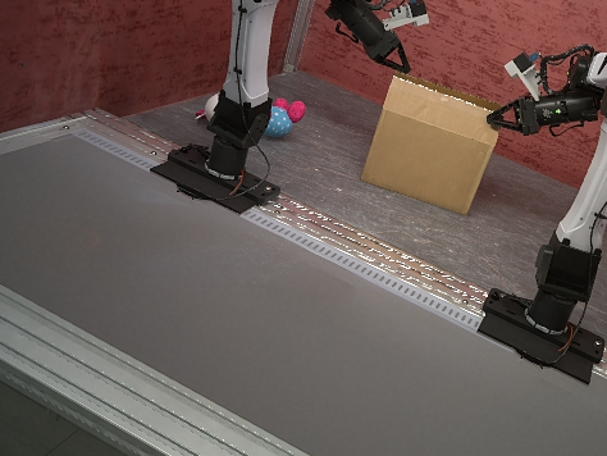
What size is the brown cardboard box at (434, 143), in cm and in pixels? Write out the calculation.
Actual span ~ 23.1 cm
Edge pixels: (377, 124), (489, 161)
Span in pixels = sqrt((489 - 377)**2 + (161 - 124)**2) = 118 px
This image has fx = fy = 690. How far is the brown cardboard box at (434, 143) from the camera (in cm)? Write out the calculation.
Distance from the camera = focal length * actual span / span in pixels = 690 * 23.1 / 118 = 135.1 cm
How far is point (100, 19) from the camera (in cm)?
123.3
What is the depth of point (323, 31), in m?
1.928
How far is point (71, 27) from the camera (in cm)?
117.7
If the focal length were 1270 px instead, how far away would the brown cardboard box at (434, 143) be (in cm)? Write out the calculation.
Distance from the camera = focal length * actual span / span in pixels = 1270 * 23.1 / 118 = 248.6 cm
